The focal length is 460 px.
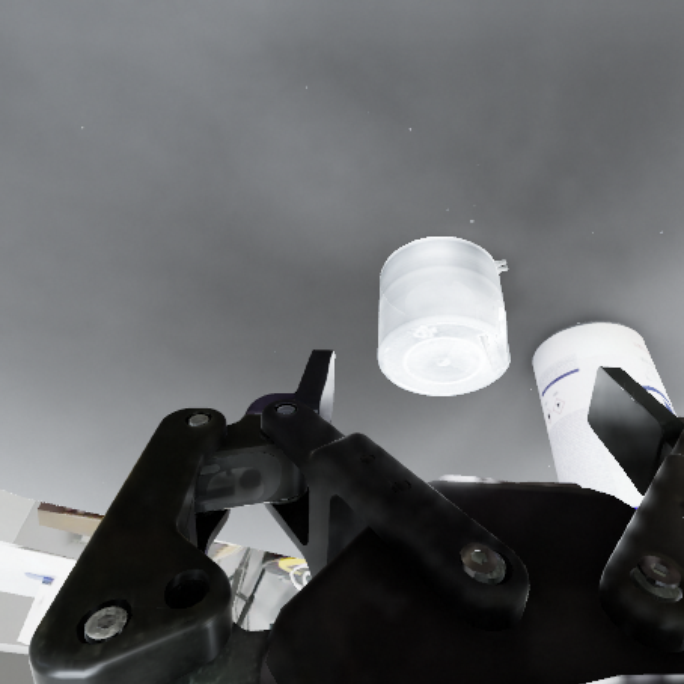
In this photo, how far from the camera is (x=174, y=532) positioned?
77 mm

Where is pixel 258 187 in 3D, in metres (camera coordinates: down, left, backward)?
(-0.068, 0.036, -0.199)

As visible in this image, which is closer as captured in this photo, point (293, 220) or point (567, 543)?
point (567, 543)

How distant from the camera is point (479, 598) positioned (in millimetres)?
63

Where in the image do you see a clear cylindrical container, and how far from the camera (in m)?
(443, 297), 0.186 m

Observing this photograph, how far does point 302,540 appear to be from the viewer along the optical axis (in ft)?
0.346

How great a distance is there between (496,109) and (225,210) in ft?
0.405

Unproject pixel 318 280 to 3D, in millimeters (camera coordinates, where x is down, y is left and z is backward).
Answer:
(-33, 12, -240)

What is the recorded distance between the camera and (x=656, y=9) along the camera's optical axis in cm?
13.1

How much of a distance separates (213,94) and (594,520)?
17.8 cm

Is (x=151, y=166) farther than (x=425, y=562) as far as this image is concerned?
Yes

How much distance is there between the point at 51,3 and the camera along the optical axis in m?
0.150

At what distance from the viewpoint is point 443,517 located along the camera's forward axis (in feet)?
0.246

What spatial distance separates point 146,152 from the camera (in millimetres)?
191

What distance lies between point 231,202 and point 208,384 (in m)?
0.162

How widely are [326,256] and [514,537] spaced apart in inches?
6.68

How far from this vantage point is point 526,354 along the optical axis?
0.272 meters

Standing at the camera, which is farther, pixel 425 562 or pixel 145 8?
pixel 145 8
